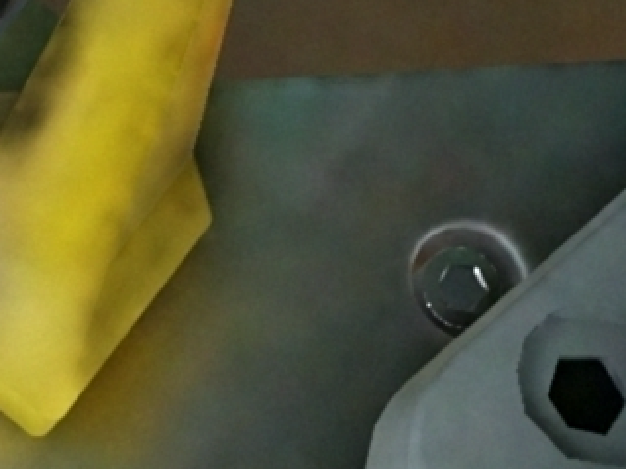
Taking 250mm as the threshold, is the surface at (193, 318) beyond it from the camera? Return a boolean. Answer: true
Quick one: depth of the surface at (36, 399)? Reply in plain English. Answer: 573mm, roughly.
distance camera the surface at (407, 130)
Reply in plain English. Answer: Estimated at 605mm.
I want to know how far the surface at (572, 332) is from the camera. Reply in plain English. Answer: Depth: 569mm.
What depth does the camera see the surface at (48, 401) at? Reply in plain English. Answer: Roughly 573mm from the viewpoint.
Depth of the surface at (497, 316) from the viewer? Reply in plain English. Answer: Depth: 565mm.
From where this photo was taken, how far away is the surface at (395, 426)? Reply in plain English. Answer: 561mm, roughly.
